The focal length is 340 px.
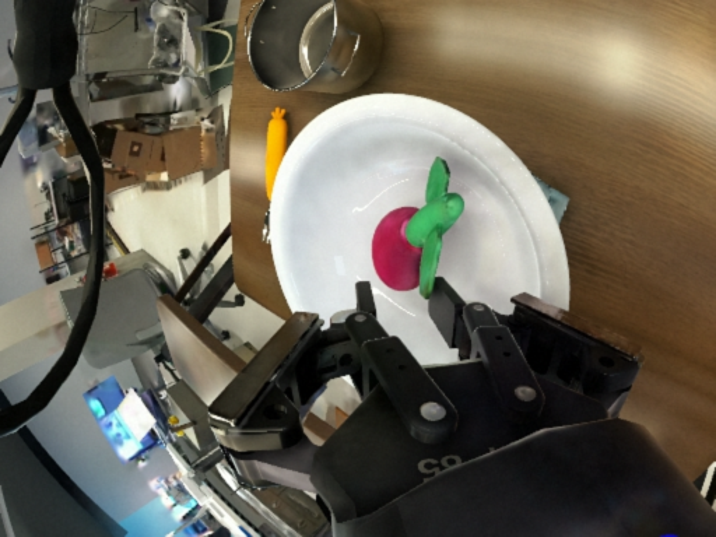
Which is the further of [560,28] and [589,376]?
[560,28]

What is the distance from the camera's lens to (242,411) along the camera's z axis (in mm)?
74

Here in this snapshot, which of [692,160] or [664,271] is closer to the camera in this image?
[692,160]

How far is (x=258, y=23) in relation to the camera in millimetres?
217

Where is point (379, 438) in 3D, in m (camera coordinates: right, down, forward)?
(0.005, 0.040, 0.073)

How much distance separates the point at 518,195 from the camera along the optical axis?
127 millimetres

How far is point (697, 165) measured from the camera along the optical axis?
129 millimetres

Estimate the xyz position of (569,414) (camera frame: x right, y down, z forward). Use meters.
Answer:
(0.057, 0.039, 0.072)

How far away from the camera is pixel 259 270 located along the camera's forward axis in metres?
0.422

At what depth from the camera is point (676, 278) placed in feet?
0.519

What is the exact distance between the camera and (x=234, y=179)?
1.292 feet

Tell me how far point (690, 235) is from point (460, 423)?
21.6 centimetres

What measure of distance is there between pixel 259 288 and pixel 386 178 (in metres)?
0.266

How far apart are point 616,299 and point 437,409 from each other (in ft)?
0.672

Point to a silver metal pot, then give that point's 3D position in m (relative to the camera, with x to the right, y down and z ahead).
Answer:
[320, 34], at (-0.034, -0.215, 0.255)

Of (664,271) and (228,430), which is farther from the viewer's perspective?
(664,271)

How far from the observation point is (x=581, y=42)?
14.9cm
